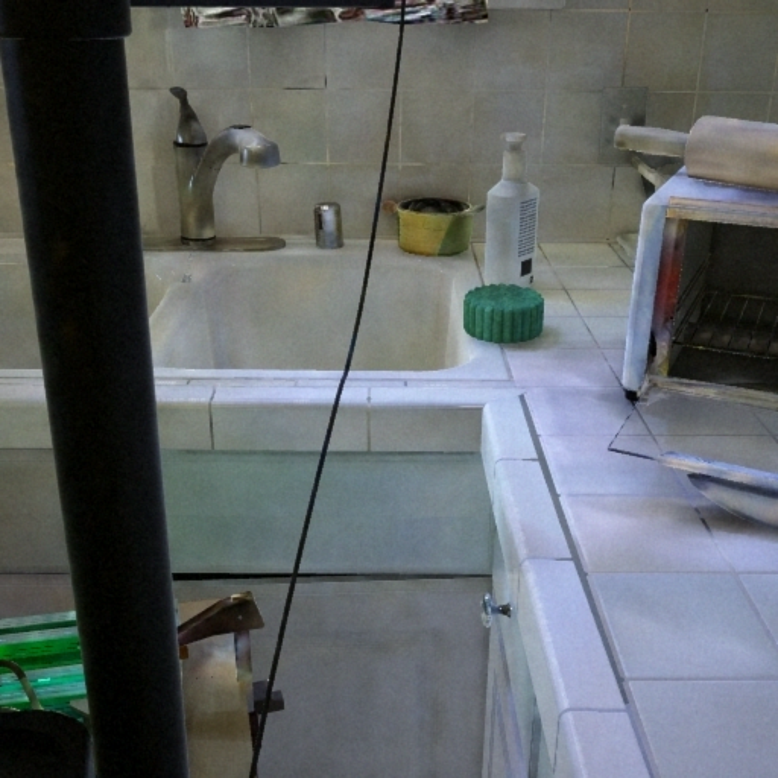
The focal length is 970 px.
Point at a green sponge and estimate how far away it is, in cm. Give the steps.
Location: (521, 313)
Opposite edges: (463, 313), (543, 313)
Apparent span = 543 − 463 = 80 px
Real span ≈ 9.2 cm
Depth = focal length × real span / apparent span = 970 × 9.2 / 80 = 111.5 cm
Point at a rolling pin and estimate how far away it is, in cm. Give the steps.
Location: (728, 163)
Opposite edges: (694, 178), (701, 117)
Apparent span = √((701 − 694)² + (178 − 117)²) = 61 px
Real span ≈ 5.8 cm
Depth = focal length × real span / apparent span = 970 × 5.8 / 61 = 92.2 cm
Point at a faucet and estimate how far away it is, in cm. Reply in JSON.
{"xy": [196, 192], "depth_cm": 140.6}
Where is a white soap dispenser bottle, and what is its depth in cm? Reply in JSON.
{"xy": [514, 234], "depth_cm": 124.8}
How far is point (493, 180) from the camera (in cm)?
148.7
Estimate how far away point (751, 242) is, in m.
1.034
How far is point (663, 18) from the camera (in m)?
1.396
